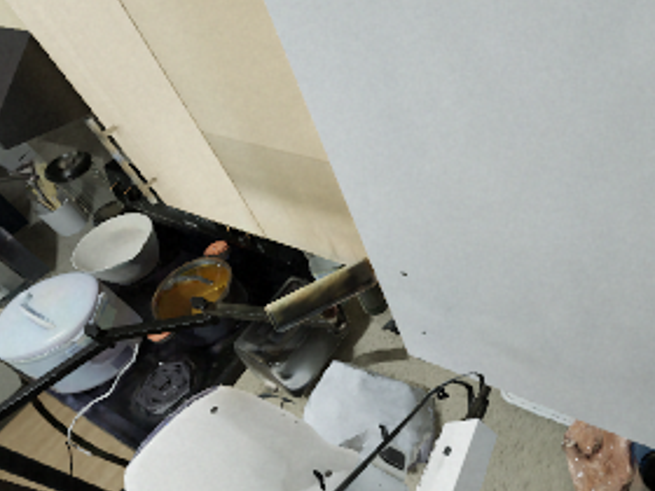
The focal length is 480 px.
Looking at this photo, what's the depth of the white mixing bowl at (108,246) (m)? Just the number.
1.956
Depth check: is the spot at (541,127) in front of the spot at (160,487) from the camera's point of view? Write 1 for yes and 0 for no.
1
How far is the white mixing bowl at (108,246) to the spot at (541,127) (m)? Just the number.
1.860
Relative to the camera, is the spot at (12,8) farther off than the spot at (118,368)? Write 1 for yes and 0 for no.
0
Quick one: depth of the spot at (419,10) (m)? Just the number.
0.279
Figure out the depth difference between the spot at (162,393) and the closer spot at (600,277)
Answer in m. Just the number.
1.181
